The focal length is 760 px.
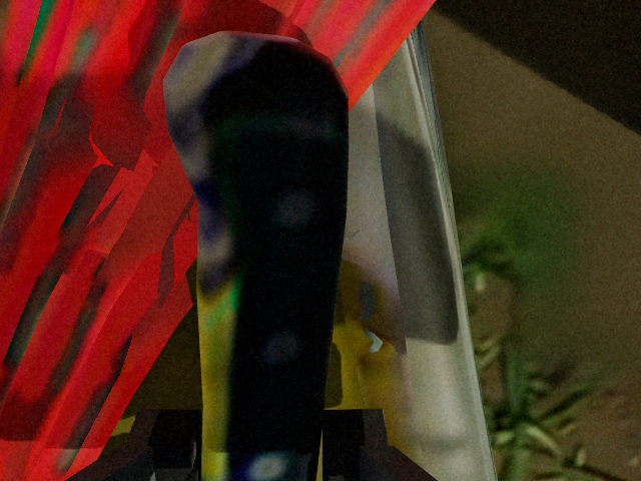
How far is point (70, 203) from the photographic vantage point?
0.16 meters

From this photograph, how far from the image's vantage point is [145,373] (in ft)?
0.60

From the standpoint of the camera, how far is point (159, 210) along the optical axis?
0.17m

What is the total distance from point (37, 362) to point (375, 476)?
0.259 feet

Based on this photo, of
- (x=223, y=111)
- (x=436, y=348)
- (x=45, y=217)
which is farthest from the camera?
(x=436, y=348)

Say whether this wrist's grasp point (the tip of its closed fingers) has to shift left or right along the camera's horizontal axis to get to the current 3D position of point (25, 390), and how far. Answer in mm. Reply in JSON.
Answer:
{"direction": "left", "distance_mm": 53}

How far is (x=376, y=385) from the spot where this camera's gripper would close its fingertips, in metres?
0.03

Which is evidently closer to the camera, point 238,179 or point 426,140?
point 238,179

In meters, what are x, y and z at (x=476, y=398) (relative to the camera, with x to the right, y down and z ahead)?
(0.042, 0.042, 0.205)

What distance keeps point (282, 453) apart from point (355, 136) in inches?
2.85

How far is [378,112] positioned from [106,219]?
0.210ft

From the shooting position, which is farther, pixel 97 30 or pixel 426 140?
pixel 426 140

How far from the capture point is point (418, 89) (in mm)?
180

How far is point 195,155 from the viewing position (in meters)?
0.14

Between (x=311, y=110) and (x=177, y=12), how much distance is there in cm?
3.4

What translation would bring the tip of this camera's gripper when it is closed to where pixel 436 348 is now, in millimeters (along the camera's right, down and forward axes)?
(42, -20, 0)

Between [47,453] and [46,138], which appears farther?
[47,453]

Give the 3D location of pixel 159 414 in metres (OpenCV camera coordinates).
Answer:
(-0.037, 0.041, 0.178)

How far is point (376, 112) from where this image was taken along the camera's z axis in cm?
16.9

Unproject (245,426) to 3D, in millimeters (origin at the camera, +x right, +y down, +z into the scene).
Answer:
(-16, 41, 168)

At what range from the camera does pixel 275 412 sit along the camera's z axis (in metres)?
0.17

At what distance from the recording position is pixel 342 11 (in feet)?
0.50

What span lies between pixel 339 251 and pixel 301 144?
2.4 centimetres

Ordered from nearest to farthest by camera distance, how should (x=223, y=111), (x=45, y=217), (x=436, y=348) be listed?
(x=223, y=111), (x=45, y=217), (x=436, y=348)

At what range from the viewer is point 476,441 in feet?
0.66

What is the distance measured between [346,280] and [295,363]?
0.102 ft
